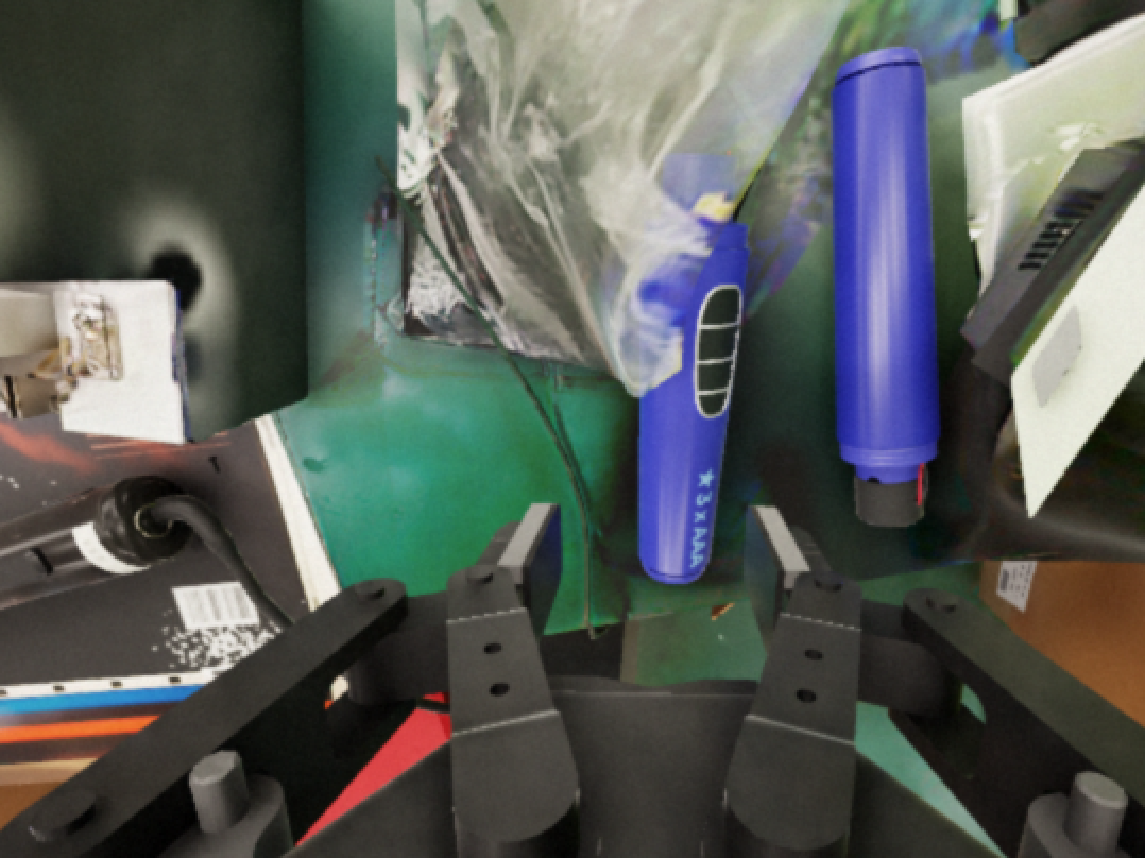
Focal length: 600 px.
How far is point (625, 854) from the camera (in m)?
0.061
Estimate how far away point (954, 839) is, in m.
0.063
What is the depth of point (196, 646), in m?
0.310
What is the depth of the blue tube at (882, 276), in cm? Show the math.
Actual size ~ 15.6 cm
Edge pixels: (874, 51), (890, 481)
Apparent size = sqrt((890 - 874)**2 + (481 - 51)**2) = 430 px
Depth = focal length * actual size / apparent size = 600 * 15.6 / 430 = 21.8 cm
